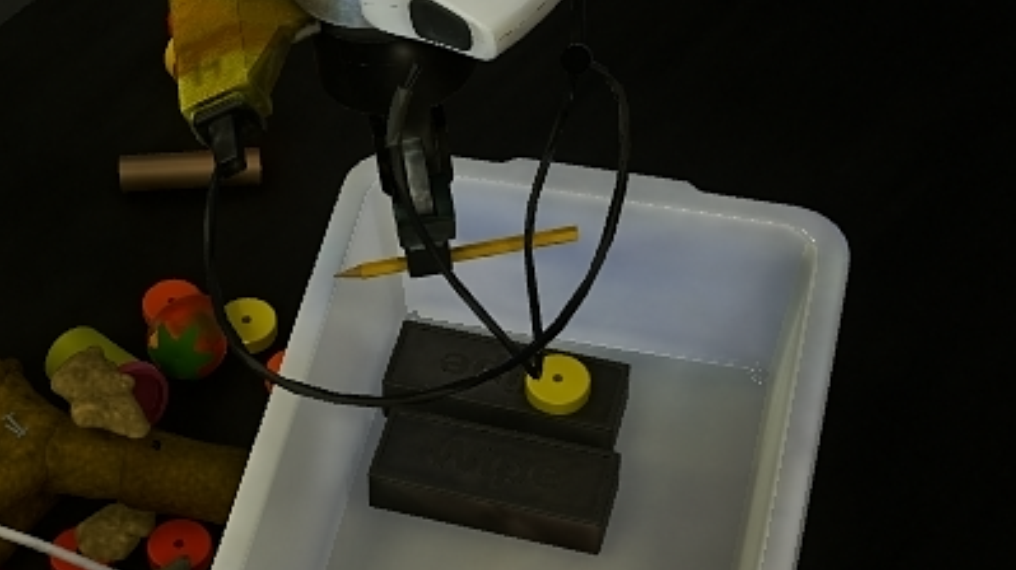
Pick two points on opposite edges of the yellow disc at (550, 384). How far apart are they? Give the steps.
Real size ≈ 3.4 cm
Edges: (524, 384), (590, 384)
Size in pixels = 590 - 524 = 66 px
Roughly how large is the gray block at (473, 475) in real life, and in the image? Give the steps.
Real size ≈ 12.6 cm
Edges: (374, 455), (613, 504)
Size in pixels = √((613 - 374)² + (504 - 455)²) = 244 px
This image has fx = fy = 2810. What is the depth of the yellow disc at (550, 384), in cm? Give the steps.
Depth = focal length · real size / size in pixels = 2810 · 3.4 / 66 = 144.8 cm
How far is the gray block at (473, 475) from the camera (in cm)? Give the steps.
Depth = focal length · real size / size in pixels = 2810 · 12.6 / 244 = 145.1 cm
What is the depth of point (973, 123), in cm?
164.7
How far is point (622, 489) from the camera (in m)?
1.477
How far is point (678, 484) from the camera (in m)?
1.476
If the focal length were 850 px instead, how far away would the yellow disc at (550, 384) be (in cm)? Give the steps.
Depth = focal length · real size / size in pixels = 850 · 3.4 / 66 = 43.8 cm
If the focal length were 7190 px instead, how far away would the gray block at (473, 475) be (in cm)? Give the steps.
Depth = focal length · real size / size in pixels = 7190 · 12.6 / 244 = 371.3 cm
